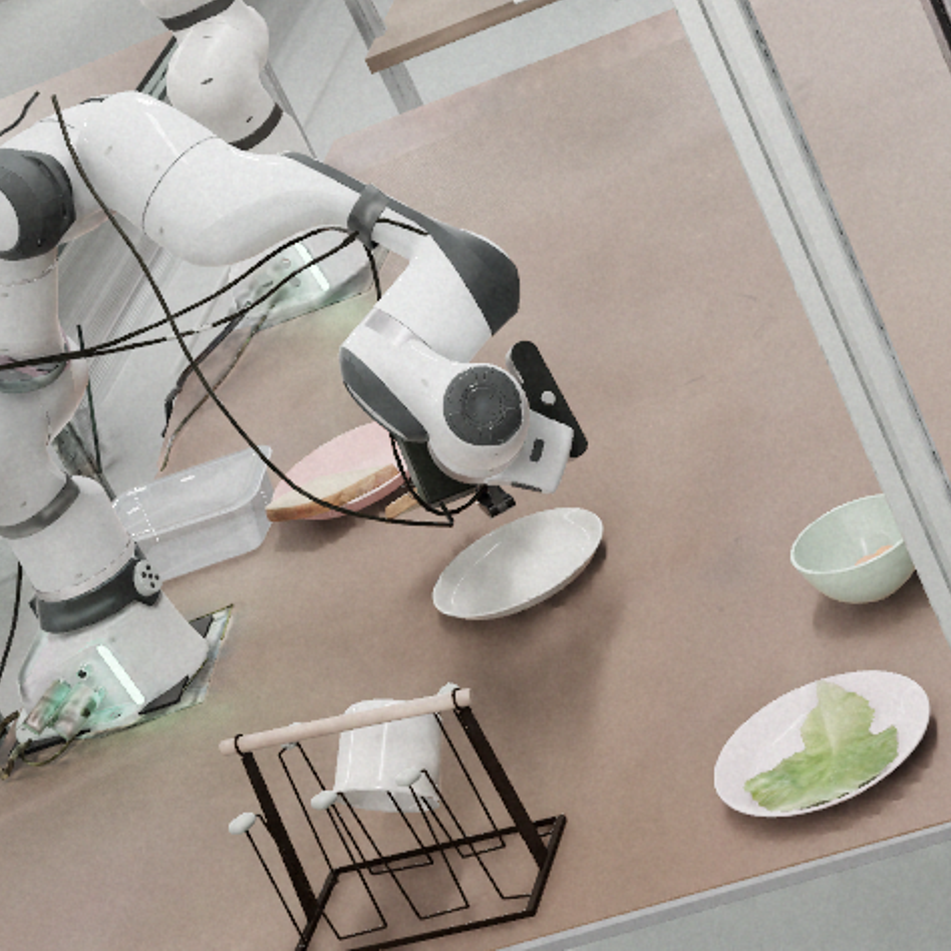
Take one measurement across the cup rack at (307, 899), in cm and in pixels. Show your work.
Physical size: about 19.8 cm
Edges: (370, 708), (425, 940)
Apparent size = sqrt((425 - 370)^2 + (940 - 708)^2) = 238 px
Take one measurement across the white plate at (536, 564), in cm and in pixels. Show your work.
Physical size: about 18.5 cm
Edges: (435, 607), (601, 524)
Apparent size = sqrt((601 - 435)^2 + (607 - 524)^2) = 186 px
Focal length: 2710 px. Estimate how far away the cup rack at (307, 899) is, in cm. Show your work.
Distance from the camera = focal length * physical size / apparent size = 2710 * 19.8 / 238 = 225.5 cm
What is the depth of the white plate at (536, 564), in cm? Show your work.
Distance from the camera = focal length * physical size / apparent size = 2710 * 18.5 / 186 = 269.5 cm
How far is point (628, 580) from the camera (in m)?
2.614
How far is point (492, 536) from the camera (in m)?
2.787
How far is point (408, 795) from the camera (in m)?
2.294
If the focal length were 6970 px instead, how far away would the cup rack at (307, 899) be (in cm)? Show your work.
Distance from the camera = focal length * physical size / apparent size = 6970 * 19.8 / 238 = 579.9 cm
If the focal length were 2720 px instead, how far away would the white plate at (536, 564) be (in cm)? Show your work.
Distance from the camera = focal length * physical size / apparent size = 2720 * 18.5 / 186 = 270.5 cm
